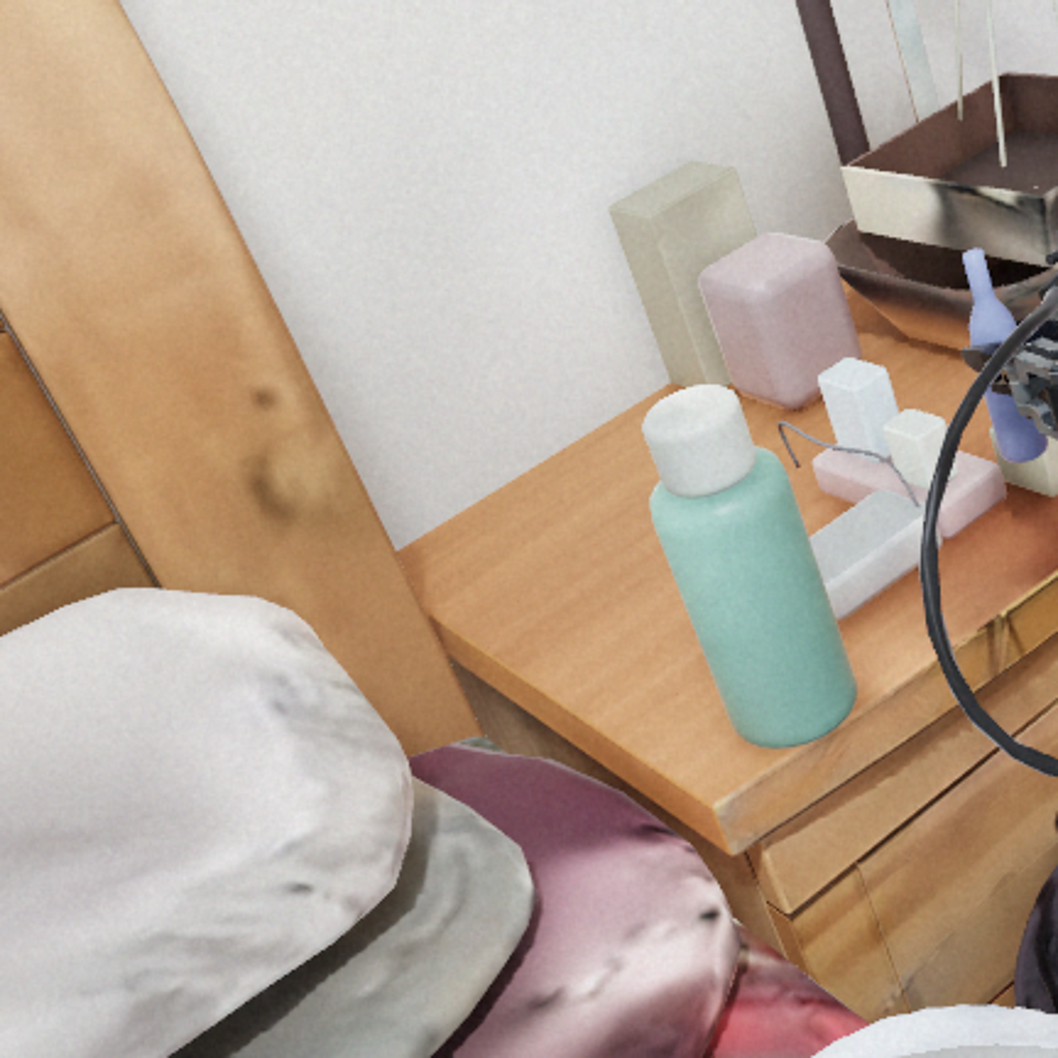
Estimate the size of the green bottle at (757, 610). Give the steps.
Physical size ≈ 17.4 cm
Edge pixels: (684, 389), (802, 744)
Size in pixels = √((802 - 684)² + (744 - 389)²) = 374 px
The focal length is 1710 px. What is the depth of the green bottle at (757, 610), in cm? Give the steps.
Depth = focal length · physical size / size in pixels = 1710 · 17.4 / 374 = 79.6 cm
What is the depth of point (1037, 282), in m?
0.971
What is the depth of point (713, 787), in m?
0.786
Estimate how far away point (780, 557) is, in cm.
74.5
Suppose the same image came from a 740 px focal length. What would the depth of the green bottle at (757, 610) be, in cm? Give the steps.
Depth = focal length · physical size / size in pixels = 740 · 17.4 / 374 = 34.4 cm
